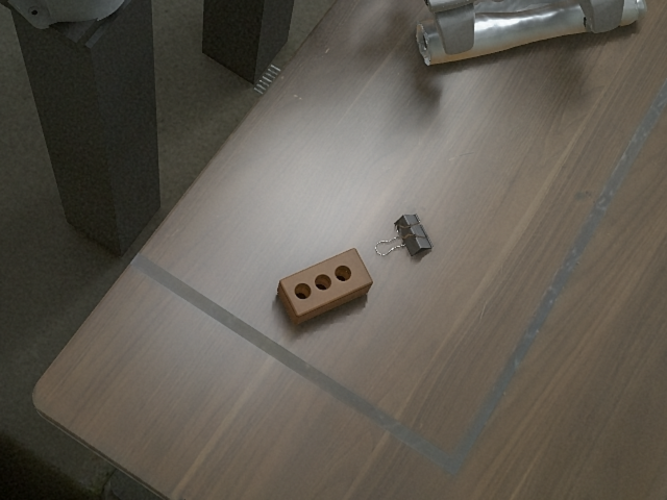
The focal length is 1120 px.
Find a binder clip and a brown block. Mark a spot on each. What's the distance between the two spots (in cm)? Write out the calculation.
Binder clip: pixel (409, 229), depth ≈ 146.7 cm
Brown block: pixel (325, 299), depth ≈ 140.1 cm
Difference in the image plane ≈ 14.1 cm
Depth difference = 146.7 − 140.1 = 6.6 cm
Distance = √(difference in the image plane² + depth difference²) = √(14.1² + 6.6²) = 15.6 cm
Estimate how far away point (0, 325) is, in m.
2.258
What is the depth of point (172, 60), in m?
2.508
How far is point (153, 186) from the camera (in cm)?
224.0
